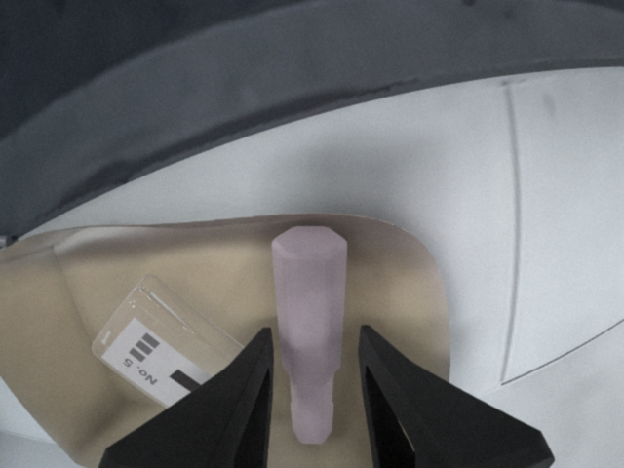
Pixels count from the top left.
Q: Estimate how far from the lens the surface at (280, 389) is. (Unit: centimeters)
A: About 13.8 cm from the camera.
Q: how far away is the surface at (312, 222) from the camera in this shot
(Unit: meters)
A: 0.104 m.
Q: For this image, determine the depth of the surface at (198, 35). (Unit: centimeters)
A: The depth is 8.2 cm.
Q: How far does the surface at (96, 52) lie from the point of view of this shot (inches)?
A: Roughly 3.2 in.
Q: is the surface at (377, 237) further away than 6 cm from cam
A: Yes
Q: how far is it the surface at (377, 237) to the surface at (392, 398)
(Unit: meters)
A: About 0.052 m apart.
